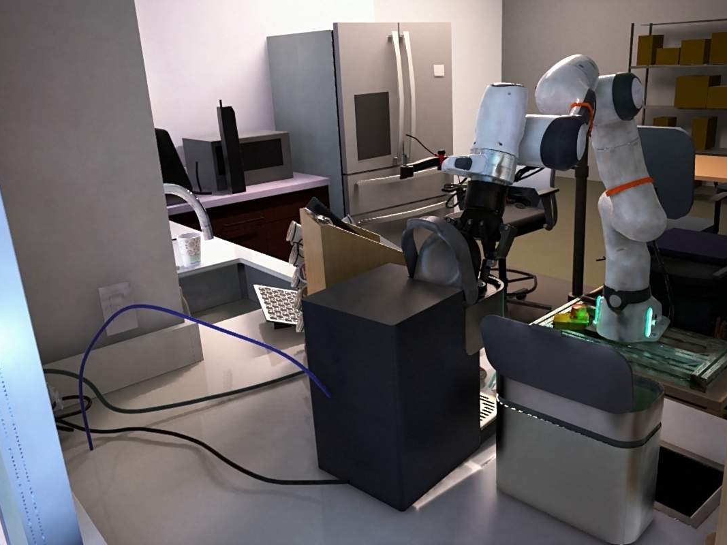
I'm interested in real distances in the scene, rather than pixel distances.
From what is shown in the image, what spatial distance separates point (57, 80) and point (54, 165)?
17.0 cm

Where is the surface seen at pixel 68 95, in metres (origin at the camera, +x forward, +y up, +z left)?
(1.335, 0.357, 0.595)

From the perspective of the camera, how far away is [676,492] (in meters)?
1.250

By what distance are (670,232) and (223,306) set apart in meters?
1.594

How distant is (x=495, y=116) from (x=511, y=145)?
0.189 ft

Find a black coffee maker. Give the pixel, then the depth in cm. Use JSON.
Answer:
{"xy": [411, 421], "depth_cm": 100.3}

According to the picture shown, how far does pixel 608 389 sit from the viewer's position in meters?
0.852

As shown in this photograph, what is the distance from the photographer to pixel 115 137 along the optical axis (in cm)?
140.8

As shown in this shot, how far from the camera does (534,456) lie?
990mm

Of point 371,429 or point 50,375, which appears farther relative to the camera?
point 50,375

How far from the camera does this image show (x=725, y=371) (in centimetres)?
161.1

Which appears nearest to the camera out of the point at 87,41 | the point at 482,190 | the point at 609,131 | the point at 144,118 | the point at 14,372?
the point at 14,372

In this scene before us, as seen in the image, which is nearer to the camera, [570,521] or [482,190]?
[570,521]

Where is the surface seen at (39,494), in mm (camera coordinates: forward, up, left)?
(818, -274, 400)

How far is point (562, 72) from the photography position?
133.0cm

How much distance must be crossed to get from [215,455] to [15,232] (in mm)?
611

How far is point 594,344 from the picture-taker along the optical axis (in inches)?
32.49

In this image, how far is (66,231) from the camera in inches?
54.59

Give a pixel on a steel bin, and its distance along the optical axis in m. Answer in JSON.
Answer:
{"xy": [603, 484], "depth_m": 0.912}
